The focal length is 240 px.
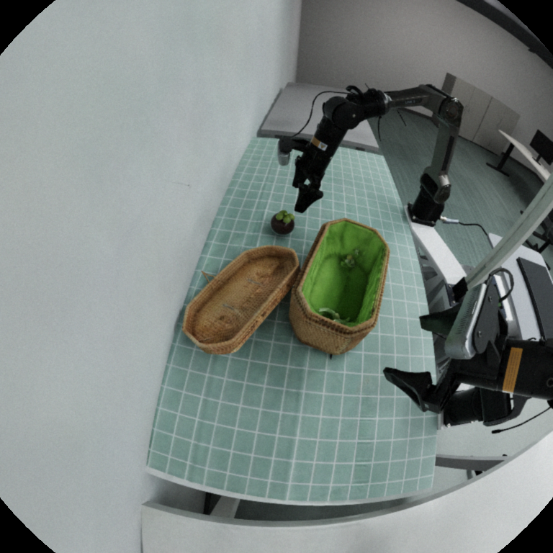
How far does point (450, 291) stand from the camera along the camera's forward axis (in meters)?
0.55

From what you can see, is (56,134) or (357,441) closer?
(56,134)

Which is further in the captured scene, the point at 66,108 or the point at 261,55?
the point at 261,55

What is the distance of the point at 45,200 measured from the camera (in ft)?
0.46

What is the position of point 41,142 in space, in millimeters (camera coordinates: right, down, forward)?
(-203, -115, 116)

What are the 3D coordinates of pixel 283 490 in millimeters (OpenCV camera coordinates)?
(12, 390, 323)

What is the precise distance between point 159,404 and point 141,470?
148 mm

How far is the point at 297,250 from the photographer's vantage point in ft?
2.02

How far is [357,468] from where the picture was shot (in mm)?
347

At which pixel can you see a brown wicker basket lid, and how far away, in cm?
(240, 283), 52.4 cm

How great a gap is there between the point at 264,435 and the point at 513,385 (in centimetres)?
40.0

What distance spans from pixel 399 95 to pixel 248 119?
674 mm

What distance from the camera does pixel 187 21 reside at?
0.782 ft

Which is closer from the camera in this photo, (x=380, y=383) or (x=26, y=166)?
(x=26, y=166)

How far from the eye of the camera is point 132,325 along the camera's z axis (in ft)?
1.05

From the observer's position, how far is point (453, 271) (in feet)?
2.24

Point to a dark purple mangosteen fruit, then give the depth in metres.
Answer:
[277, 221], 0.599 metres

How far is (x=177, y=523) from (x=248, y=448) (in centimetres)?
23.3

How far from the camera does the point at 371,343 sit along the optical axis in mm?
489
